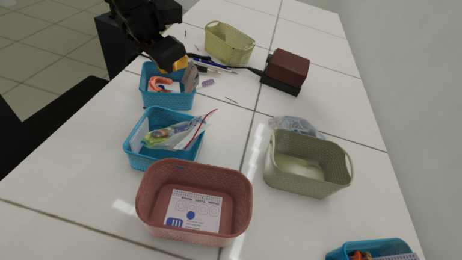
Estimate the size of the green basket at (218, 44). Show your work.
Actual size ≈ 19.2 cm
Endpoints: (205, 31), (249, 57)
Apparent size = √((249 − 205)² + (57 − 31)²) = 51 px
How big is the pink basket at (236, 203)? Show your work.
Actual size ≈ 20.1 cm
Endpoints: (136, 193), (252, 211)
Apparent size = √((252 − 136)² + (211 − 193)²) = 117 px
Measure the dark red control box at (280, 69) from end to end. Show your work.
Actual size ≈ 14.1 cm
Endpoints: (267, 64), (305, 79)
Apparent size = √((305 − 267)² + (79 − 64)²) = 41 px
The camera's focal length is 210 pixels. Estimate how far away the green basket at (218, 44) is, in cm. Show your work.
Depth = focal length × actual size / apparent size = 210 × 19.2 / 51 = 79.1 cm
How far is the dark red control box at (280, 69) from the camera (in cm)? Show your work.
Depth = focal length × actual size / apparent size = 210 × 14.1 / 41 = 72.2 cm
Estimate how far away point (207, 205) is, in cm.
45.1
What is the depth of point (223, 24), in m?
0.868
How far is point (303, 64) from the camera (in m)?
0.767
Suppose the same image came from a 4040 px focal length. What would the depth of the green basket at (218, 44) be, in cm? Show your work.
Depth = focal length × actual size / apparent size = 4040 × 19.2 / 51 = 1520.9 cm
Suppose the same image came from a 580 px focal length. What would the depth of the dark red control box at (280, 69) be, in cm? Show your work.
Depth = focal length × actual size / apparent size = 580 × 14.1 / 41 = 199.5 cm
